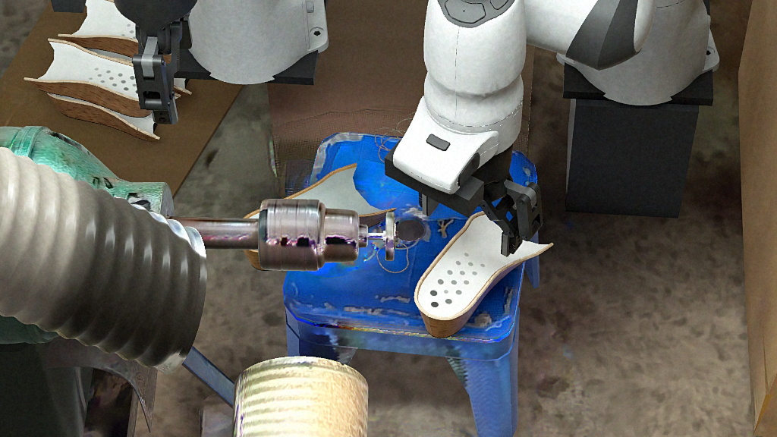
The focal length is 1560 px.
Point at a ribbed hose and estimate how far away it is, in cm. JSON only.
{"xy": [63, 252], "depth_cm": 103.7}
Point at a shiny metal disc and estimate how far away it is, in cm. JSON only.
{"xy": [390, 244], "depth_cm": 120.7}
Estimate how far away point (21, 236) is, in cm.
101.8
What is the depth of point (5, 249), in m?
1.014
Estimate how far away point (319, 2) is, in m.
1.887
